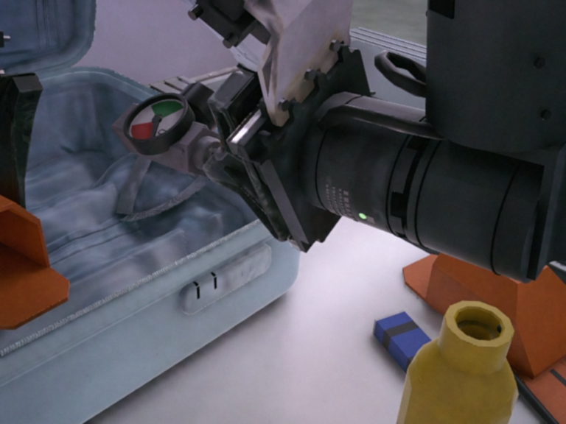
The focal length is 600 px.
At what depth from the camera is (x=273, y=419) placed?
47.1 cm

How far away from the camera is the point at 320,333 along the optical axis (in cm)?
55.3

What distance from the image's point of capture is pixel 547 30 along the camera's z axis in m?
0.175

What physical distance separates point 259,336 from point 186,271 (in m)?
0.134

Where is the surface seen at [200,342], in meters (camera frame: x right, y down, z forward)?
(-0.069, 0.110, 0.504)

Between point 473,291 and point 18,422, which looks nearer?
point 18,422

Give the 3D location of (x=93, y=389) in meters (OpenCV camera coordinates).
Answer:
(-0.137, 0.129, 0.433)

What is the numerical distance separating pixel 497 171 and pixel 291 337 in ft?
1.179

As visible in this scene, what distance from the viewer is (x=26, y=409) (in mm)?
395

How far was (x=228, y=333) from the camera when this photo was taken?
54.9cm

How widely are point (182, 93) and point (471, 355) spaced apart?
9.87 inches

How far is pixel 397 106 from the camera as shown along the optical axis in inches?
10.34

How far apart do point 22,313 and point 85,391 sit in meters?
0.073

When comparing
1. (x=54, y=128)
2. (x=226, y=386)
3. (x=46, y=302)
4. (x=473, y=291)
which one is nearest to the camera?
(x=46, y=302)

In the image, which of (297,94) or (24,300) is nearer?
(297,94)

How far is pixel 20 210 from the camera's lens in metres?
0.456

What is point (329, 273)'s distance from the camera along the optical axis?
0.627m
